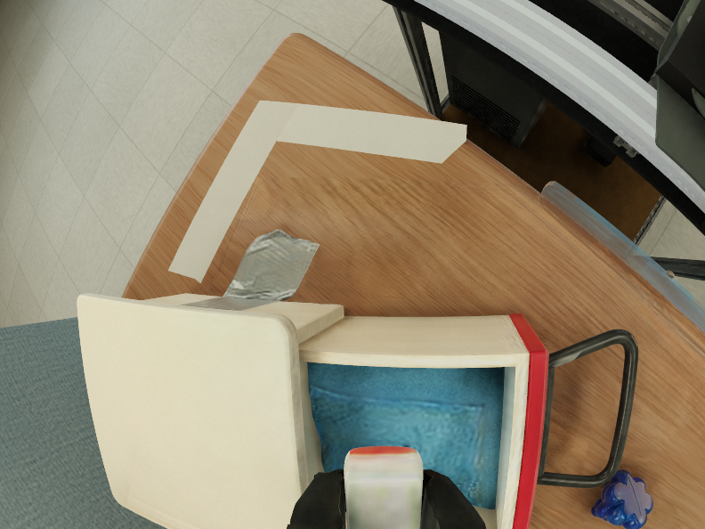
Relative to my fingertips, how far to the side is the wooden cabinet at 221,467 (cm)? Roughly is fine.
8 to the left

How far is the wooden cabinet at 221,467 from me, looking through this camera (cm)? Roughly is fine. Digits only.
15

